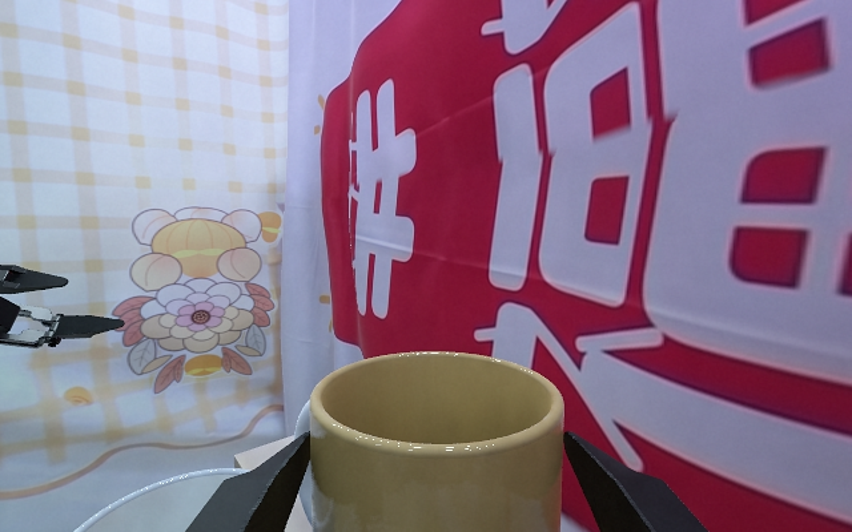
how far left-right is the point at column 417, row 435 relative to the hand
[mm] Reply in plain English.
Should be 9 millimetres left.
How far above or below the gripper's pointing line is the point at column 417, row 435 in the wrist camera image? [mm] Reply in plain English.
Jog 22 millimetres down.
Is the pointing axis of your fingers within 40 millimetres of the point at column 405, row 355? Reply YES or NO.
YES
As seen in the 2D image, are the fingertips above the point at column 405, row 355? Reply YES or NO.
NO.
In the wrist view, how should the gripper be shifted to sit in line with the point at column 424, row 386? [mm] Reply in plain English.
Move 6 millimetres left and 0 millimetres up to align with the point at column 424, row 386.
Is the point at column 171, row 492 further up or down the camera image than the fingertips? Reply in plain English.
The point at column 171, row 492 is further down in the camera image.
